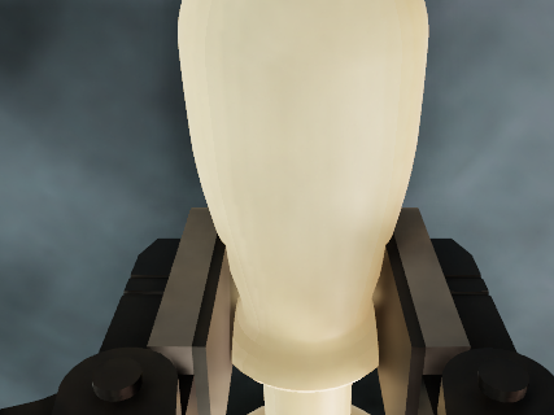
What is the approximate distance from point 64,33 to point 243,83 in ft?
0.156

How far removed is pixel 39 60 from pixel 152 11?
0.021m

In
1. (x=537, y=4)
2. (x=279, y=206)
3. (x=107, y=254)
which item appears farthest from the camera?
(x=107, y=254)

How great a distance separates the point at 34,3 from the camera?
10.9 cm

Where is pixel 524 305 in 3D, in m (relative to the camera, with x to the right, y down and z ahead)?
(0.049, 0.019, 0.134)

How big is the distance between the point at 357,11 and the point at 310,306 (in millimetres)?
42

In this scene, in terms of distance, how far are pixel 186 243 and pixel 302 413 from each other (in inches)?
1.41

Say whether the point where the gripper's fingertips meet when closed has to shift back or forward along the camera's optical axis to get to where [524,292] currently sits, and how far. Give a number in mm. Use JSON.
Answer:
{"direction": "forward", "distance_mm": 24}

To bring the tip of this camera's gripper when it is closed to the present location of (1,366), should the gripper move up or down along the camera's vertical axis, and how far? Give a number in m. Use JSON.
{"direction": "down", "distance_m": 0.021}

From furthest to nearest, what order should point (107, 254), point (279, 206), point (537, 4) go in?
point (107, 254)
point (537, 4)
point (279, 206)

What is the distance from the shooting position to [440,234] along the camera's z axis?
12.7 centimetres

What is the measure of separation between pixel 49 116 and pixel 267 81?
5.6 cm

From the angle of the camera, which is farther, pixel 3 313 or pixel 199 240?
pixel 3 313

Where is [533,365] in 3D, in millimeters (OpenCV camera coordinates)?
(27, 17, 72)

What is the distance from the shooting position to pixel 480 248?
0.420 ft

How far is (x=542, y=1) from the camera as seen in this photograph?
4.21 inches

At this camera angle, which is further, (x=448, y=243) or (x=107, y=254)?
(x=107, y=254)

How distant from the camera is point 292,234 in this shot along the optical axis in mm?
87

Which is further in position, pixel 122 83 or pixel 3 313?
pixel 3 313

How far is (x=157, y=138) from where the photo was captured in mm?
119

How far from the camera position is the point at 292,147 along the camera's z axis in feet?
0.261

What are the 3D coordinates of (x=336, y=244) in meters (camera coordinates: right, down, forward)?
(0.008, 0.005, 0.089)

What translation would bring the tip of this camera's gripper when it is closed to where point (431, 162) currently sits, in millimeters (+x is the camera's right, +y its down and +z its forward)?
(23, -19, 12)

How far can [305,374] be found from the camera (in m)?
0.100

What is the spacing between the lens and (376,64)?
0.252 ft

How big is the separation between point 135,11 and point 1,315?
0.223 feet

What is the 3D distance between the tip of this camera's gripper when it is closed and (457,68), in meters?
0.043
